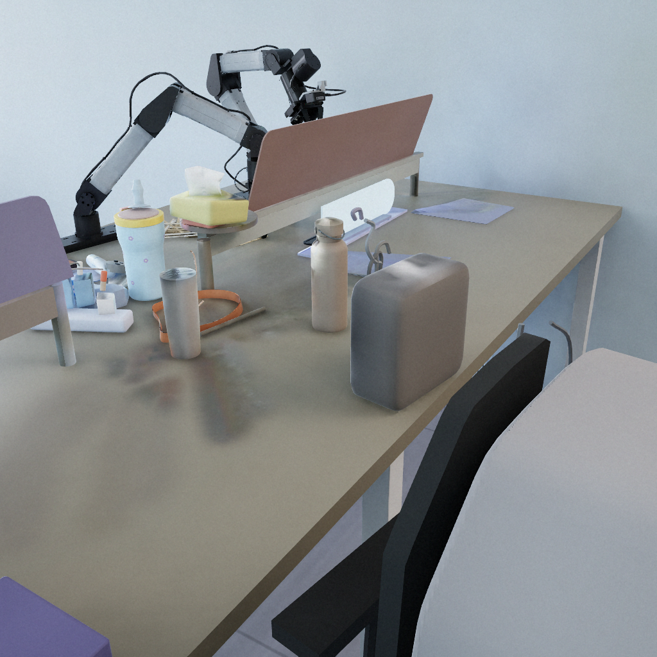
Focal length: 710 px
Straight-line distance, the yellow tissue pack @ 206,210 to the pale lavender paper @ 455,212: 0.93 meters.
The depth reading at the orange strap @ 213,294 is 1.51 meters.
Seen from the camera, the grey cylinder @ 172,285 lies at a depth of 1.19 meters.
